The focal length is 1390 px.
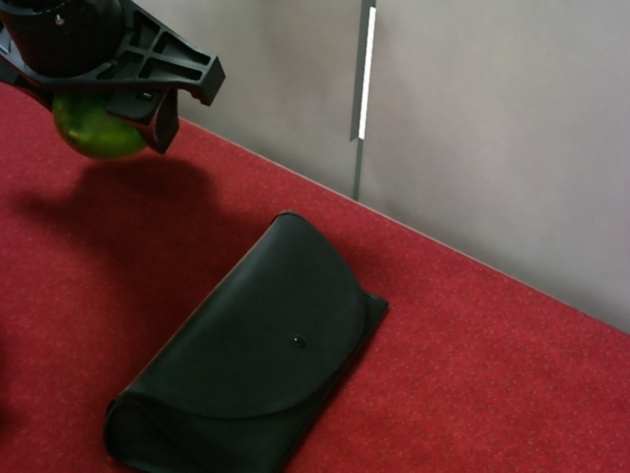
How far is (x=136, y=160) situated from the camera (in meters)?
0.84

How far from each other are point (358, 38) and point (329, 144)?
7.8cm

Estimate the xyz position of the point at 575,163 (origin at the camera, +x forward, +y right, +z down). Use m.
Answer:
(0.744, 0.140, -0.039)

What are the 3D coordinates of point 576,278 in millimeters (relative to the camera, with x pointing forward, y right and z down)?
(774, 146, 24)

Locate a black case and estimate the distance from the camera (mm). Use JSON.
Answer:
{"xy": [236, 407], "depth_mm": 622}

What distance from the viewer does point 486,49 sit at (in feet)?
2.47

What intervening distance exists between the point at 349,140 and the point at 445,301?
15.0cm

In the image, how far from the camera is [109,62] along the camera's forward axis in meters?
0.72

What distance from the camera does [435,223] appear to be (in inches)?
32.55

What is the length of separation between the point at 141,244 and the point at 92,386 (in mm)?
123

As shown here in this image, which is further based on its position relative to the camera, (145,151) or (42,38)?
(145,151)

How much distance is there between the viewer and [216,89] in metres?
0.72

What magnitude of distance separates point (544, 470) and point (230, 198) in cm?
26.7

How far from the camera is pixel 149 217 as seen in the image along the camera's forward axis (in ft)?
2.58

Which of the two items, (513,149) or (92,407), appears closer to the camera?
(92,407)

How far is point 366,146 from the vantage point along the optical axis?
838 mm

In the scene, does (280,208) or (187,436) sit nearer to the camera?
(187,436)

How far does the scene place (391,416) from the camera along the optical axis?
658 mm
